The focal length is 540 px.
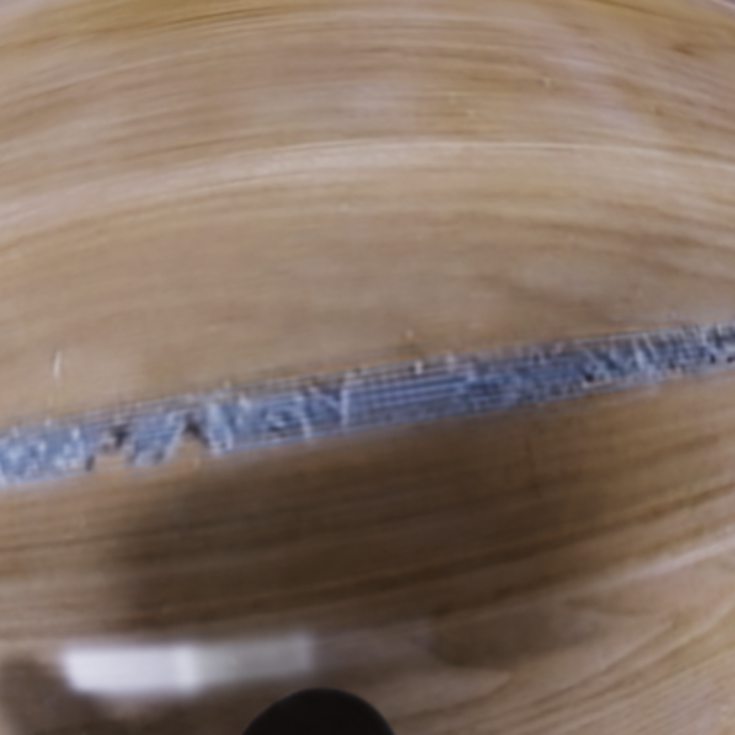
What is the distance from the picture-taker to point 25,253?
6.85 inches

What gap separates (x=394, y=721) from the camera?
152mm

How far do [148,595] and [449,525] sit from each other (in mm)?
101

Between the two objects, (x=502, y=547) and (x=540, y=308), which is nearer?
(x=502, y=547)

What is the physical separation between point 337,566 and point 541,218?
0.494 ft

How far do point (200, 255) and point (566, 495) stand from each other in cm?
15.3

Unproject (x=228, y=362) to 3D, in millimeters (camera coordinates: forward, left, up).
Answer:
(173, 45, 2)

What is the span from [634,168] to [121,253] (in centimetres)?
21.9

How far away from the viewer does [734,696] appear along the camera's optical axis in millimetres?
167

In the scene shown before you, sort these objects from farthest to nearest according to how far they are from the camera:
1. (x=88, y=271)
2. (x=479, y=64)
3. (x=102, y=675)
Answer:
(x=479, y=64) > (x=88, y=271) > (x=102, y=675)

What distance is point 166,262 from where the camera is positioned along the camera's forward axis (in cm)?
17.9

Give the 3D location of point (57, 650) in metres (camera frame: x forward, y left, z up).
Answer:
(0.142, 0.103, -0.094)

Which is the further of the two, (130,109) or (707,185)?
(707,185)

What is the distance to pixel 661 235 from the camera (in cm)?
21.0

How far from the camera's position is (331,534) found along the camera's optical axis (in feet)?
0.54

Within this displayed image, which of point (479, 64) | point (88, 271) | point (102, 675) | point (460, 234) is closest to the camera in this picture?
point (102, 675)

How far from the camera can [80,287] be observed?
173 mm

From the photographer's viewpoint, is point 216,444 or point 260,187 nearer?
point 216,444

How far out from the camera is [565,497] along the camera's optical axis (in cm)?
17.7

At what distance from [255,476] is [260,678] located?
0.219ft

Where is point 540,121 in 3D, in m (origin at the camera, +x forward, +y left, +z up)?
(0.216, -0.078, 0.109)

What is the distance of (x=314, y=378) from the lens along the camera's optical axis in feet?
0.58

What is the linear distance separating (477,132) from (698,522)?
179mm
